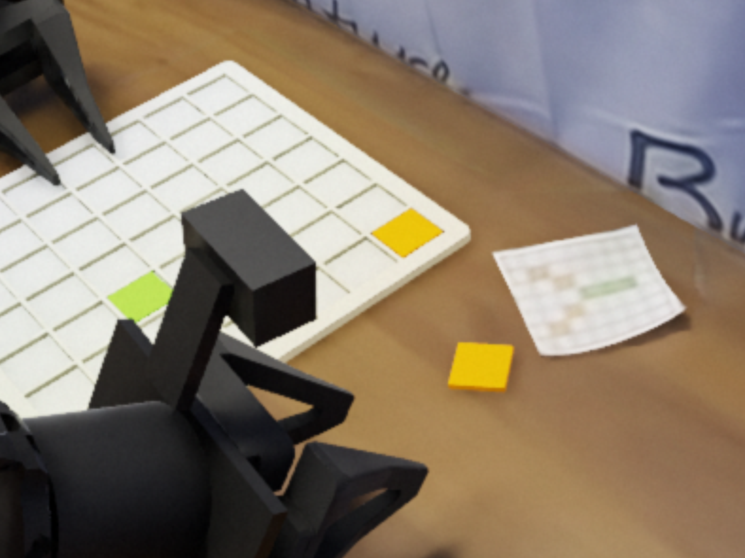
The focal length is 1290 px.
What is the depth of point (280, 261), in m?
0.38
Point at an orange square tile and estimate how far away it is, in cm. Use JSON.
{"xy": [486, 375], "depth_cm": 57.6}
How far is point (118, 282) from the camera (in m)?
0.65
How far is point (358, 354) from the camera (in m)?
0.60
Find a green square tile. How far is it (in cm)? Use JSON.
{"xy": [135, 294], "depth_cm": 63.3}
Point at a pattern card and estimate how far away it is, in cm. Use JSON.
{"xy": [575, 311], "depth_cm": 60.4}
